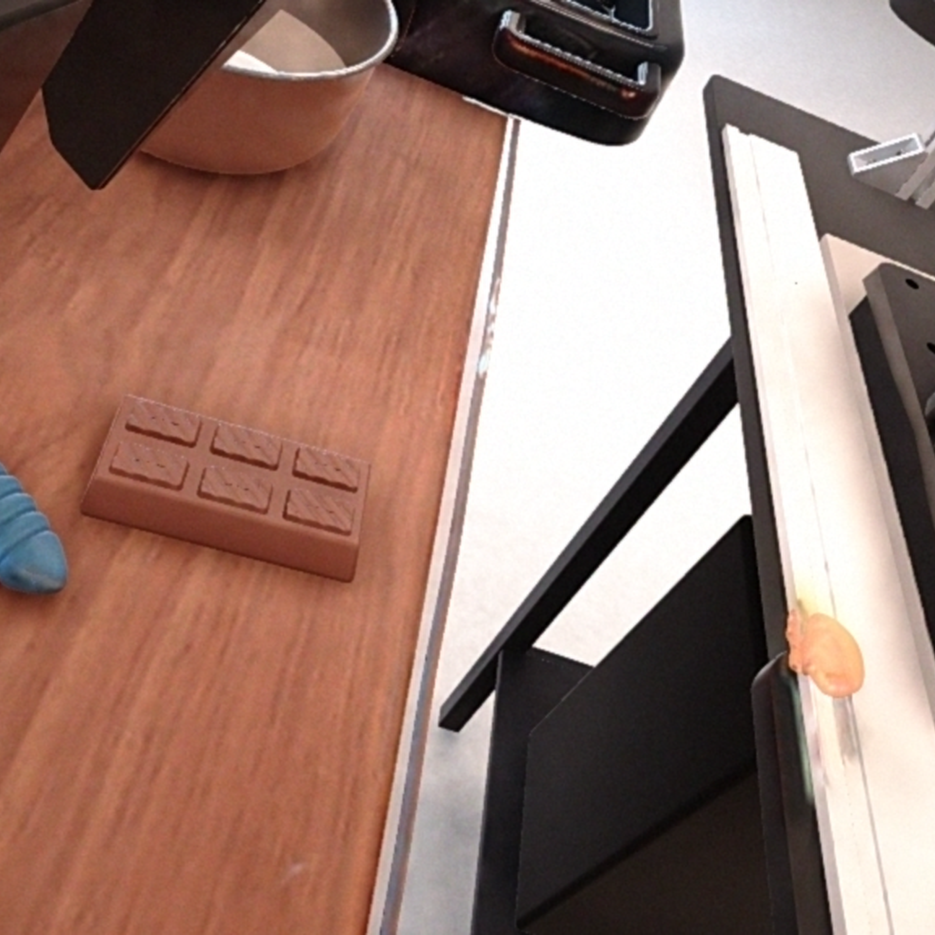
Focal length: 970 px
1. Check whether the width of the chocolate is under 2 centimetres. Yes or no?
No
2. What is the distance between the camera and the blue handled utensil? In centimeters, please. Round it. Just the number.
20
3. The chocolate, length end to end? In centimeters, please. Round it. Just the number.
6
